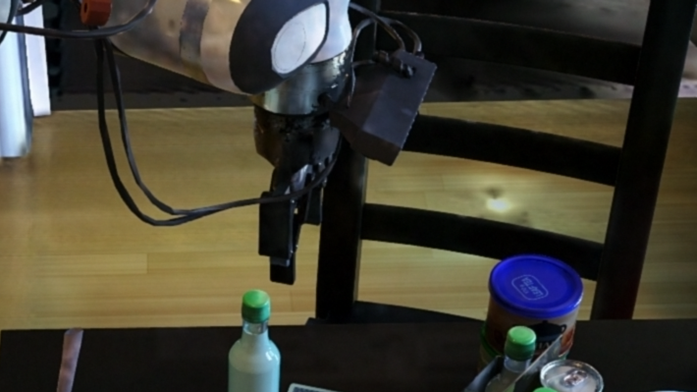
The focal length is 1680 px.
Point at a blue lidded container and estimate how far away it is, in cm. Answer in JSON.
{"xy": [527, 279], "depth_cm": 159.2}
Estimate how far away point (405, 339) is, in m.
1.722
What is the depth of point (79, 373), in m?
1.684
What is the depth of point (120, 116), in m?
1.246
